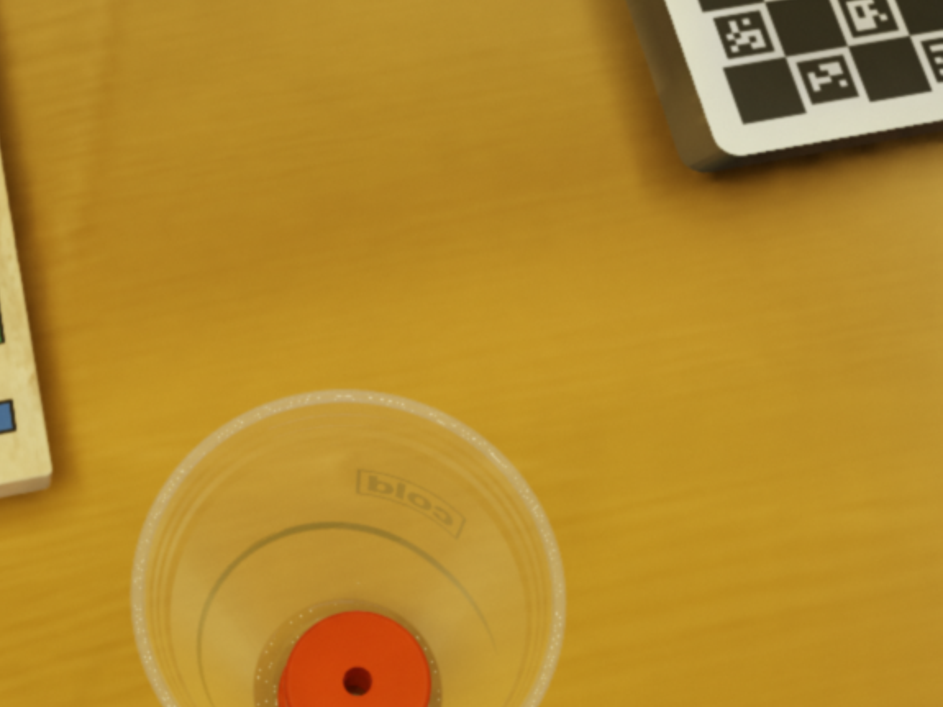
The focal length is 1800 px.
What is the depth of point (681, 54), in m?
0.542
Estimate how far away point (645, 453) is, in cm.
51.9
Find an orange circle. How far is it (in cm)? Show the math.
Pixel: (394, 689)
Endpoints: (283, 685), (430, 685)
Apparent size = 430 - 283 = 147 px
Real size ≈ 3.8 cm
Distance from the camera = focal length · real size / apparent size = 1800 · 3.8 / 147 = 46.5 cm
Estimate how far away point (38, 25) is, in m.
0.574
